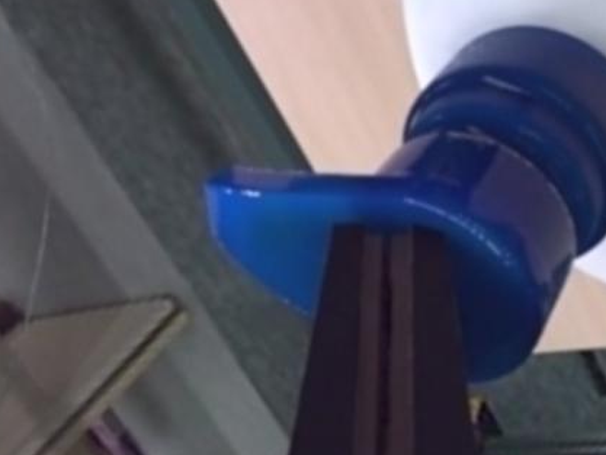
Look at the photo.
Give me the range from the camera to the point at column 499, row 332.
approx. 116 mm
How far from the camera would you say the point at column 592, row 324 is?
approx. 544 mm
depth of the point at column 467, row 210
approx. 108 mm
Give the depth of the point at column 329, row 258 relative to the camera.
approx. 108 mm
